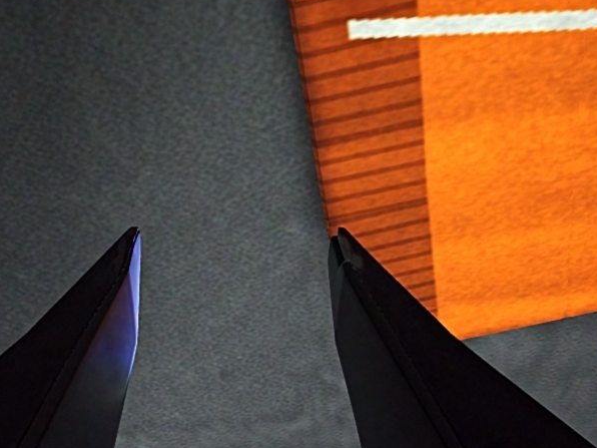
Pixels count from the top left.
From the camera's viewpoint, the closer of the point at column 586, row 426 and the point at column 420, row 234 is the point at column 420, row 234.
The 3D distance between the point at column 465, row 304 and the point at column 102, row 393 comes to 16 centimeters.
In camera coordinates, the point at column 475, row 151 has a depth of 19 centimeters.
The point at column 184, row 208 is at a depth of 19 centimeters.
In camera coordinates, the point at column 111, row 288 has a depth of 10 centimeters.
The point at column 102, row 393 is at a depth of 9 centimeters.
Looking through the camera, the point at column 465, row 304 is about 23 centimeters away.
